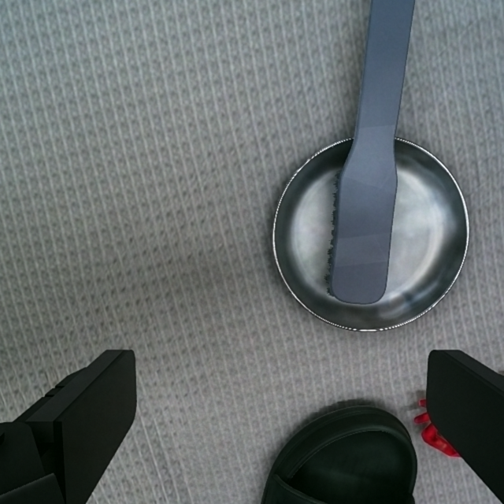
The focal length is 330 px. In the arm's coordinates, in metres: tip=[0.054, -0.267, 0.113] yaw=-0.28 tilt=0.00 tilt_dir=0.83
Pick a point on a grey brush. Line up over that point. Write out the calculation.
Grey brush: pixel (366, 164)
Going straight down, the gripper lands at: (262, 282)
Offset right in the image ~ 0.066 m
Offset up in the image ~ 0.083 m
Image right, in the arm's axes = (cos(yaw), sin(yaw)) = (cos(-0.28), sin(-0.28)) = (0.961, -0.276)
Image up, in the arm's axes = (-sin(yaw), cos(yaw)) = (0.276, 0.961)
Move = offset right * image right + offset up * image up = 0.066 * (0.961, -0.276) + 0.083 * (0.276, 0.961) = (0.086, 0.062) m
New position = tip + move = (0.054, -0.267) + (0.086, 0.062) = (0.140, -0.205) m
Distance to move = sqrt(0.086**2 + 0.062**2) = 0.106 m
Lined up before moving (within 0.02 m)? 0.106 >= 0.02, so no
